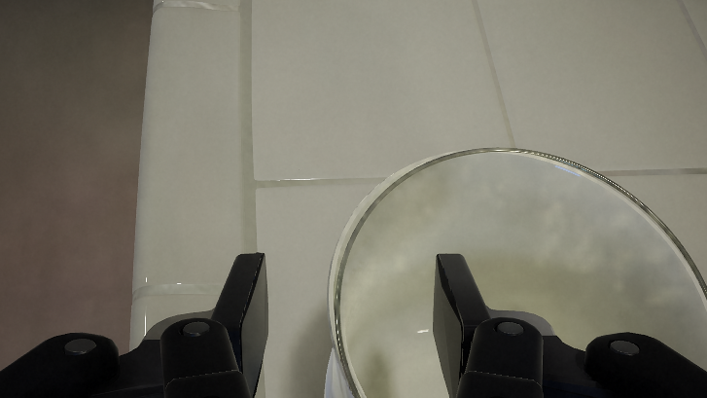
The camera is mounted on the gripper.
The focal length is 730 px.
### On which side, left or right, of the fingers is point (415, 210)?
right

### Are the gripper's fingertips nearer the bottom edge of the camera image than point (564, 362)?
No.

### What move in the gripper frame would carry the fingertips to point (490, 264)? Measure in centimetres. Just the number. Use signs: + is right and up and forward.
(4.4, -1.3, 4.7)

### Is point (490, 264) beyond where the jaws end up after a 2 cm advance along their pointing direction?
Yes.

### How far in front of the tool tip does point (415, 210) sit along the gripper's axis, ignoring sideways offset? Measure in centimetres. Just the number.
2.3

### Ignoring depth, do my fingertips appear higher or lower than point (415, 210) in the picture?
Lower.

